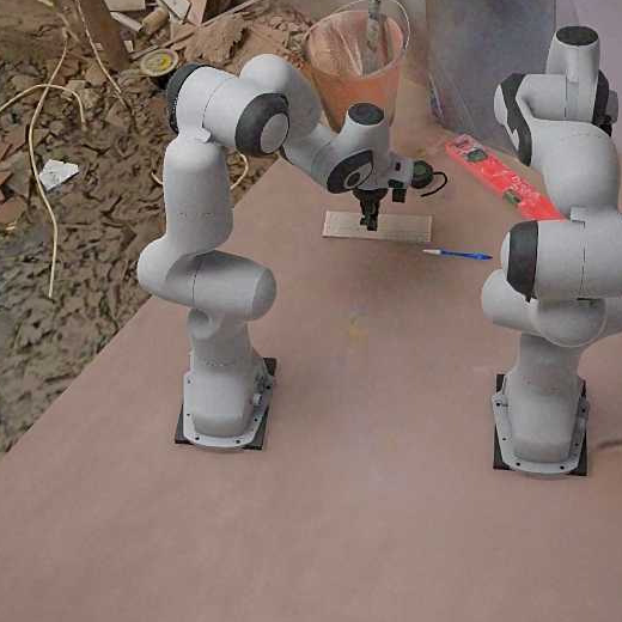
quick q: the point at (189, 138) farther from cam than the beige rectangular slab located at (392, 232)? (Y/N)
N.
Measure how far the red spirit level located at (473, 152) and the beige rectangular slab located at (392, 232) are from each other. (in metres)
0.29
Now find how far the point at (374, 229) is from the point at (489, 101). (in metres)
0.42
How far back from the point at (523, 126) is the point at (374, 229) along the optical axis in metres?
0.67
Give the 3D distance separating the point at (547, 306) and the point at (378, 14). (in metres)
1.15
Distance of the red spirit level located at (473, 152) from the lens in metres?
2.59
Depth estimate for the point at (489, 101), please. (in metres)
2.56
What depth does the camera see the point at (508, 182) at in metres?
2.52
